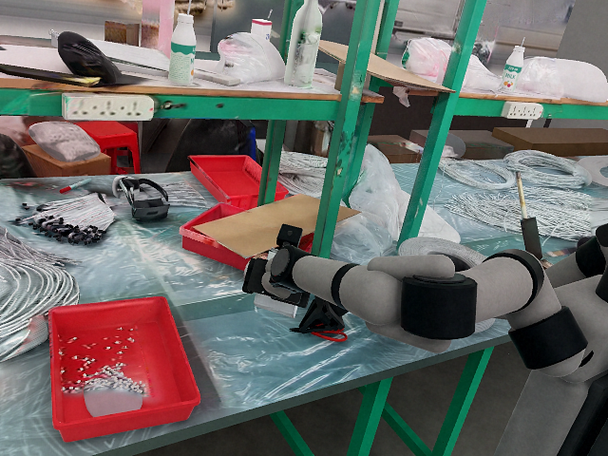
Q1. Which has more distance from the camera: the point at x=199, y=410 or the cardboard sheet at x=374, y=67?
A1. Looks like the cardboard sheet at x=374, y=67.

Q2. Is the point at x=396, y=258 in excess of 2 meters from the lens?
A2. No.

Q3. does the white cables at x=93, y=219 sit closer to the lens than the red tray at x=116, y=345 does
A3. No.

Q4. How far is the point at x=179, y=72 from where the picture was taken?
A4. Its depth is about 1.19 meters.

